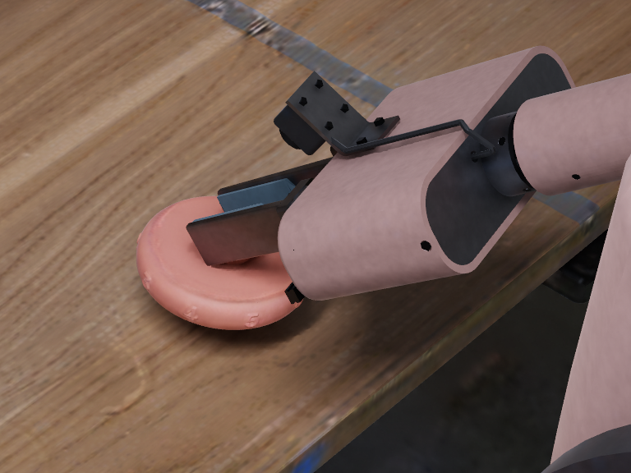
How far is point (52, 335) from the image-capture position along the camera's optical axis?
1.609 meters

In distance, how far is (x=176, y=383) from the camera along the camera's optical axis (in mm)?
1596

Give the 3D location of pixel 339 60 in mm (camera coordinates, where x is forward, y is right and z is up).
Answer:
(1804, 13, 93)

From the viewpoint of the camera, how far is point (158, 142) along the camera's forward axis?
172.9 cm

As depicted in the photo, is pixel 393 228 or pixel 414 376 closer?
pixel 393 228

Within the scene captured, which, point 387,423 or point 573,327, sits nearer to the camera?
point 573,327

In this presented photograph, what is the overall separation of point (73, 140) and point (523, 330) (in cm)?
49.6

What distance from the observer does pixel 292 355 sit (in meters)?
1.623

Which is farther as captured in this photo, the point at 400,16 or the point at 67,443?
the point at 400,16

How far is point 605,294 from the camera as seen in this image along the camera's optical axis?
0.812 metres

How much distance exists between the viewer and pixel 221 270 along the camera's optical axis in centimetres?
160.2

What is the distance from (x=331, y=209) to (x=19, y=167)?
10.30 inches

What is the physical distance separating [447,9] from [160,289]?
330 mm

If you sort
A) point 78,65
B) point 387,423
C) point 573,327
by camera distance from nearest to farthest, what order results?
point 78,65 → point 573,327 → point 387,423

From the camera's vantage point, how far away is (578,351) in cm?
83.4

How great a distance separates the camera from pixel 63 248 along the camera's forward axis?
5.436 feet

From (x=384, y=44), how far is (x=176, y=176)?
0.553ft

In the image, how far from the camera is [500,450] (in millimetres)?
2195

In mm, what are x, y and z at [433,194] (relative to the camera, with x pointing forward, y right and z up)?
(1462, 50, 18)

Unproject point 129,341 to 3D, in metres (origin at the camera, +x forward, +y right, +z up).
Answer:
(1.613, -0.088, -0.050)

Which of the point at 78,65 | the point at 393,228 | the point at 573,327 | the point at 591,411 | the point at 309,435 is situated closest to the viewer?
the point at 591,411

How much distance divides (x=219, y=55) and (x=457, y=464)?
0.518 m

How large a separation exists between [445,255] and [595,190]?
305 millimetres
